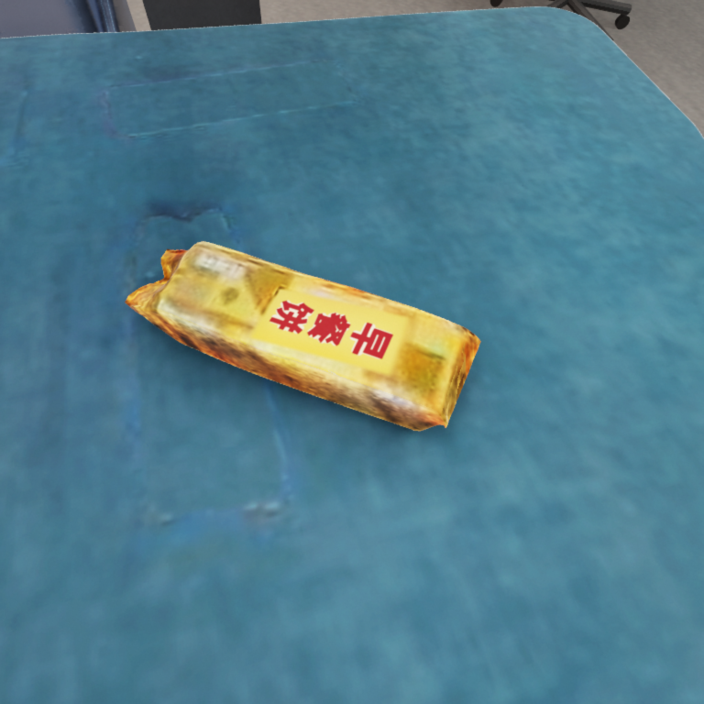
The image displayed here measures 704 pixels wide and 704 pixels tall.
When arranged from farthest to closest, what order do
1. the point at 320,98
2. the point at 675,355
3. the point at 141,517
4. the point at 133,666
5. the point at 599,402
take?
the point at 320,98, the point at 675,355, the point at 599,402, the point at 141,517, the point at 133,666

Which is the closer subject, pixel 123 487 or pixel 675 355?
pixel 123 487

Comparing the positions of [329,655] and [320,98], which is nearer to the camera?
[329,655]

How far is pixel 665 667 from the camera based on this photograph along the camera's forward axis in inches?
8.36

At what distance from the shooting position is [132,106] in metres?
0.39

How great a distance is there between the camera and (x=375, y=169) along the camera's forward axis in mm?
374

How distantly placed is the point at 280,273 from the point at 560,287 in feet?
0.67

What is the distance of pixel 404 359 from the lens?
0.24 m

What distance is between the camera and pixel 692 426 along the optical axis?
0.28m

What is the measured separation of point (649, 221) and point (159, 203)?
1.294 ft

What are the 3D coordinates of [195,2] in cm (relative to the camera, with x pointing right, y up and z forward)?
(-19.4, 43.3, 54.6)

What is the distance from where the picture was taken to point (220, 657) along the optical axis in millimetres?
203

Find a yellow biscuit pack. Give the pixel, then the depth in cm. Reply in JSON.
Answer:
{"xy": [280, 329], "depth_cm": 24.3}

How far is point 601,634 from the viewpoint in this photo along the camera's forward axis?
21.7cm

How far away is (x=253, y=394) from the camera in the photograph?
0.27 m

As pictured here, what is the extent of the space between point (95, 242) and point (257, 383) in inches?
6.53

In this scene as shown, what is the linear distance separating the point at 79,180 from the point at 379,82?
289mm

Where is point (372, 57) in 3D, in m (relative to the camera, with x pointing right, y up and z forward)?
(0.021, 0.307, 0.459)
